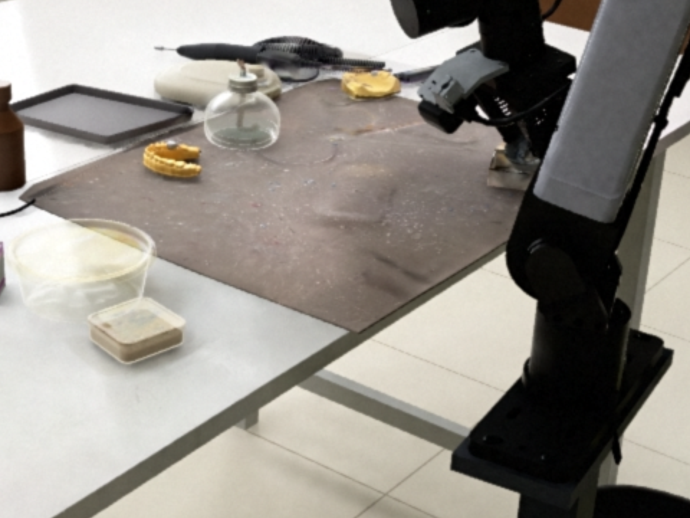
the surface at [5, 494] depth from viewpoint	0.86 m
the brown bottle at [7, 147]/the surface at [630, 245] farther from lens	the surface at [630, 245]
nearer item, the surface at [401, 507] vs the surface at [240, 81]	the surface at [240, 81]
the surface at [309, 85] camera range	1.54 m
